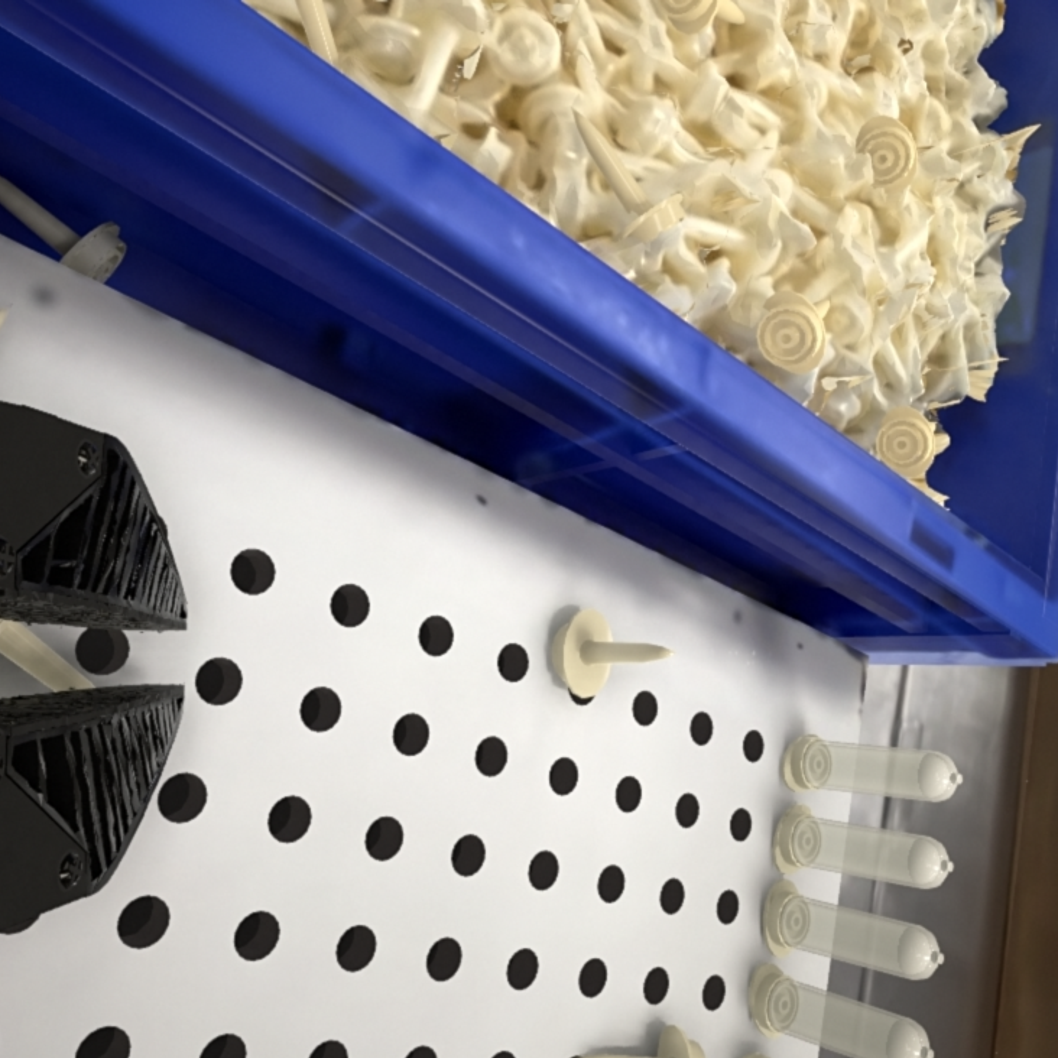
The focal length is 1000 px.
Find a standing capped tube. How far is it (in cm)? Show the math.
Position in the image: (781, 927)
Opposite edges: (763, 911), (934, 971)
Size in the image = √((934 − 763)² + (971 − 911)²) = 181 px
Physical size ≈ 5.3 cm
Depth = focal length × physical size / size in the image = 1000 × 5.3 / 181 = 29.3 cm
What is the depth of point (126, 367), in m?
0.20
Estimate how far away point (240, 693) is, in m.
0.21
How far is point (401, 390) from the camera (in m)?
0.29
